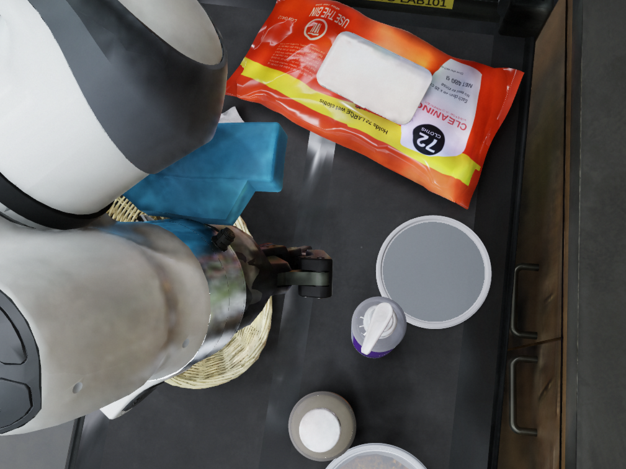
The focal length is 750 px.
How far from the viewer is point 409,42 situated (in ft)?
2.58

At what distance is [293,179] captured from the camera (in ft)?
2.66

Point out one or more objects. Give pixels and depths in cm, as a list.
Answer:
- lid (456, 283): 77.6 cm

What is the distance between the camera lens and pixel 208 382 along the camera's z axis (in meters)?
0.72

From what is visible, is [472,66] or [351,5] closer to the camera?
[472,66]

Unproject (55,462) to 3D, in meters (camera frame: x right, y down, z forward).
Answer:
(-0.539, 0.478, 1.563)

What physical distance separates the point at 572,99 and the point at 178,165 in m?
0.52

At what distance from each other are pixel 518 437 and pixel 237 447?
0.48m

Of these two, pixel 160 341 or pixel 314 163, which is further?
pixel 314 163

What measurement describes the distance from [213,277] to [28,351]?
0.437 feet

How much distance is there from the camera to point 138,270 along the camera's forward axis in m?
0.34

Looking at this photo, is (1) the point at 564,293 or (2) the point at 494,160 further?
(1) the point at 564,293

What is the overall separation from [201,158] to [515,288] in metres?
0.66

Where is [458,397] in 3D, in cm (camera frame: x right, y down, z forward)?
(14.7, 16.5, 75.6)

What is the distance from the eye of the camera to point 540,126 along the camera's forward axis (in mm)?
1053

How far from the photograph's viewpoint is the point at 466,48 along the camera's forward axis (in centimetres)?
83.3

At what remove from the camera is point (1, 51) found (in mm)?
307

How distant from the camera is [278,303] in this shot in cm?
78.4
